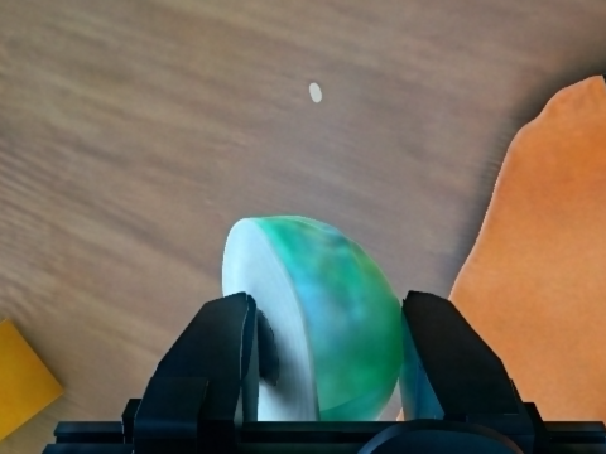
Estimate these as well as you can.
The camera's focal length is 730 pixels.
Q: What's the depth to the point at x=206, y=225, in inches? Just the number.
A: 9.4
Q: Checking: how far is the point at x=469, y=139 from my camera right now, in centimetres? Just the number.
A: 19.6
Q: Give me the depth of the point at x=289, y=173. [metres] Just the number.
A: 0.221
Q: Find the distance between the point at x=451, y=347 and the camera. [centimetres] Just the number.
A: 14.0
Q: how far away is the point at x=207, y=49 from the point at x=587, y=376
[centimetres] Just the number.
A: 14.4
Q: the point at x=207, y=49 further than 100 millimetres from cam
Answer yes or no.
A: yes
